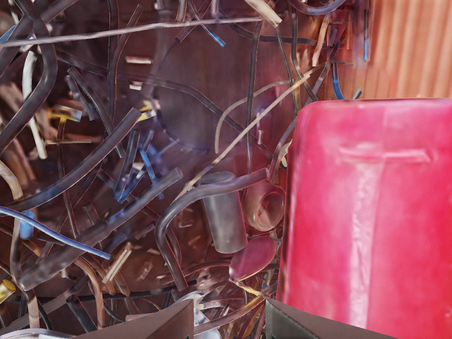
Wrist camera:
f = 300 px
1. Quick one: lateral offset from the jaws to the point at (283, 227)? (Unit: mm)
right: 32
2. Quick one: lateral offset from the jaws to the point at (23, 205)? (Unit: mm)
left: 83
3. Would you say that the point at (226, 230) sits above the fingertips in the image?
yes
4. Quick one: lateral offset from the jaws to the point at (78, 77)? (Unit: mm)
left: 61
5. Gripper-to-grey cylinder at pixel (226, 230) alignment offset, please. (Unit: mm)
left: 1, then up: 12
